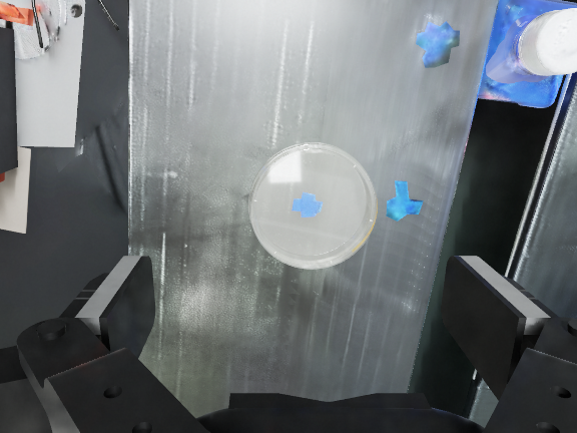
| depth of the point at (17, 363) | 3.2 inches |
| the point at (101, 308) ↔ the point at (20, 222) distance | 18.8 inches |
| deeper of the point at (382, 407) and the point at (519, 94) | The point at (519, 94) |
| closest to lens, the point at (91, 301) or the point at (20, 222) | The point at (91, 301) |
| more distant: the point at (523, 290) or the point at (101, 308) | The point at (523, 290) |
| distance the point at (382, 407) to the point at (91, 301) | 2.6 inches |
